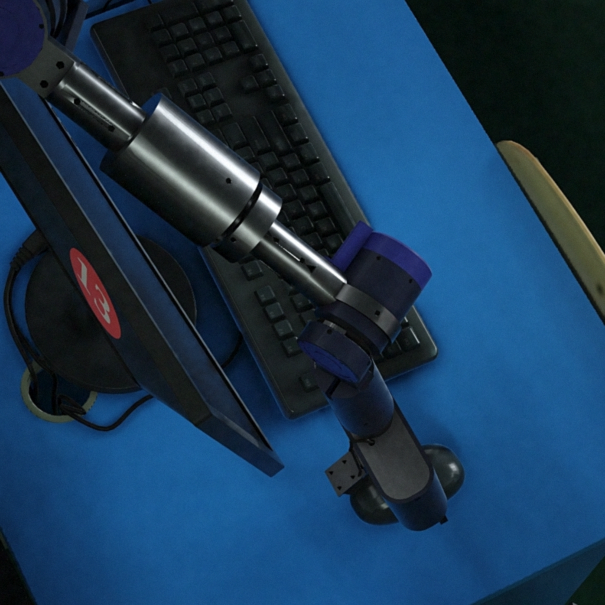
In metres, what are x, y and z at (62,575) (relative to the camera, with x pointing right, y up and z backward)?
(-0.213, -0.242, -1.679)

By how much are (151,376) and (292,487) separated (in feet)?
1.07

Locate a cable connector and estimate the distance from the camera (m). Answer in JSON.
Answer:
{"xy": [38, 244], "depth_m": 1.785}

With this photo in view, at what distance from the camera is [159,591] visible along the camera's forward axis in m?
1.68

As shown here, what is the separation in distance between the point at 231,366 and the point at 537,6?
50.69 inches

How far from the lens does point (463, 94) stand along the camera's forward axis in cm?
280.4

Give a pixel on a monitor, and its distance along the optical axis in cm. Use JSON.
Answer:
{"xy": [89, 318], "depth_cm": 172.6}

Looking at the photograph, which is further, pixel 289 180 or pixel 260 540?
pixel 289 180

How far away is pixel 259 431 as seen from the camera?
5.423 ft

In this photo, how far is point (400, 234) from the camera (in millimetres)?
1848

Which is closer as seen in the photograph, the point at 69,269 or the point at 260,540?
the point at 69,269

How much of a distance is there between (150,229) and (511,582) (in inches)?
18.90

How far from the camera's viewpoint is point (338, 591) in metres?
1.70

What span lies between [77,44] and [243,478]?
48.5 cm

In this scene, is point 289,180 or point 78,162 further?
point 289,180

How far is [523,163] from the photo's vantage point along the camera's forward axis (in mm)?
1887

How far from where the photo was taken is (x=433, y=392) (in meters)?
1.78

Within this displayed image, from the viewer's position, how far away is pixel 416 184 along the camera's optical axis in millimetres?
1872

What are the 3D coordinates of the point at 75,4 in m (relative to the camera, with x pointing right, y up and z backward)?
(-0.175, 0.230, -1.464)
